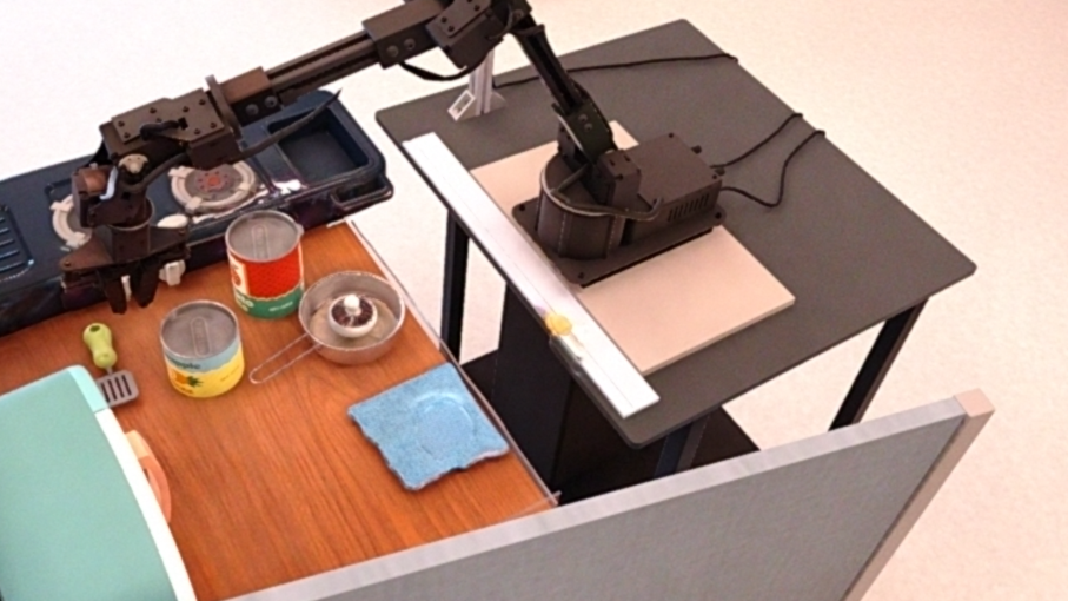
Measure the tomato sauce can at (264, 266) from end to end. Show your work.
Physical size ≈ 10.2 cm
Endpoints: (264, 210), (264, 319)
Size in pixels = 319 - 210 = 109 px
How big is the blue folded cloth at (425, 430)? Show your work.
Physical size ≈ 9.6 cm
Endpoints: (381, 452), (477, 406)
Size in pixels = √((477 - 381)² + (452 - 406)²) = 106 px
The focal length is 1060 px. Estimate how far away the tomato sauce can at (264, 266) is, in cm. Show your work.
Distance = focal length × physical size / size in pixels = 1060 × 10.2 / 109 = 99.2 cm
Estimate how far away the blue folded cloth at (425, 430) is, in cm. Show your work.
Distance = focal length × physical size / size in pixels = 1060 × 9.6 / 106 = 96.0 cm
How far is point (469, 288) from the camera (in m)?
2.030
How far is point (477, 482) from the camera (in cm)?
90.9
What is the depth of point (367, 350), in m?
0.966
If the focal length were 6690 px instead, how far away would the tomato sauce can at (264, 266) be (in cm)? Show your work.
Distance = focal length × physical size / size in pixels = 6690 × 10.2 / 109 = 626.0 cm
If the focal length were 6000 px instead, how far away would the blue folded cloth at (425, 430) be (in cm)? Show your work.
Distance = focal length × physical size / size in pixels = 6000 × 9.6 / 106 = 543.4 cm
